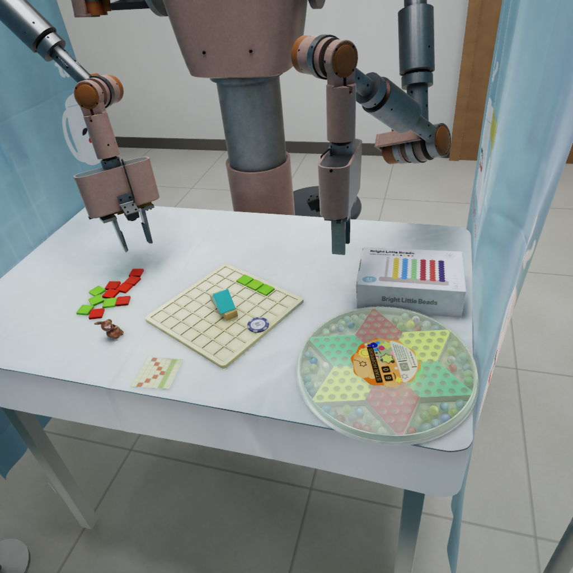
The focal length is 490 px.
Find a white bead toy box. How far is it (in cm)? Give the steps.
Pixel: (421, 289)
Opposite edges: (357, 276), (465, 285)
Apparent size = sqrt((465 - 357)^2 + (285 - 276)^2) = 108 px
Physical size: about 18.8 cm
Distance = focal length * physical size / apparent size = 490 * 18.8 / 108 = 85.3 cm
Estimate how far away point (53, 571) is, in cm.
131.2
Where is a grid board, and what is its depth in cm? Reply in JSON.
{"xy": [186, 308], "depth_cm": 95.4}
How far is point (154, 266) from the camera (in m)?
1.096
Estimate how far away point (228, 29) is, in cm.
105.2
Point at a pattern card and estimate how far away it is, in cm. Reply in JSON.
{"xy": [149, 372], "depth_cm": 83.5}
